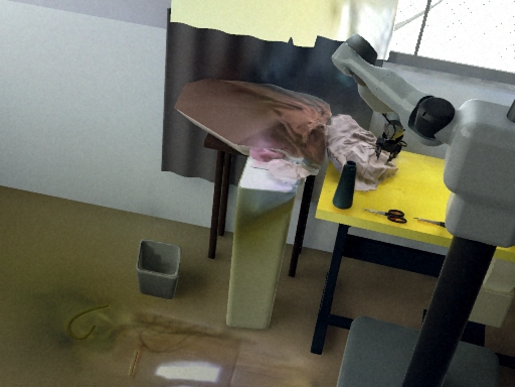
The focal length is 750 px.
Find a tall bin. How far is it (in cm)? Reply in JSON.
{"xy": [258, 213], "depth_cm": 274.5}
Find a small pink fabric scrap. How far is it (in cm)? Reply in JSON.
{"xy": [290, 169], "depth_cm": 273.6}
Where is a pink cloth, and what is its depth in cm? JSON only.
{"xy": [259, 152], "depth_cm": 282.3}
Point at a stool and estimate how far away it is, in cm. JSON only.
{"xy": [222, 169], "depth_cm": 315.1}
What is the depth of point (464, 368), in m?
2.75
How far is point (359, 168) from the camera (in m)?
2.78
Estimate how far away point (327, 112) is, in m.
2.94
